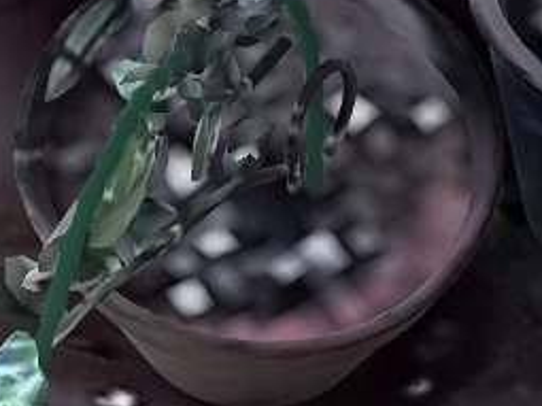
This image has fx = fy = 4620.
The spot at pixel [128, 330] — depth?
a: 2.30 m b: 1.51 m
a

How far does the spot at pixel [500, 22] lie from the point of view of this shot?
a: 9.41 m b: 4.69 m c: 2.34 m
c

Guess how far the spot at pixel [402, 266] is from the lens.
a: 4.25 m b: 2.30 m c: 0.67 m d: 1.24 m
b

Looking at this photo, what's the depth of the spot at pixel [400, 52]?
a: 4.88 m b: 2.37 m
b

Please give distance of the spot at pixel [402, 266] from the spot at pixel [358, 334].
a: 0.03 m b: 0.06 m c: 0.10 m
b

What depth would a depth sensor at the camera report for the spot at pixel [226, 283]?
a: 2.29 m b: 14.57 m c: 7.86 m d: 4.24 m
a

How far is the spot at pixel [226, 283] located from the spot at pixel [500, 22]?
a: 0.05 m b: 0.20 m c: 0.10 m d: 0.02 m
b

Tell me the distance from the camera to the spot at pixel [358, 334].
a: 1.41 m b: 0.88 m c: 2.26 m d: 3.62 m
c

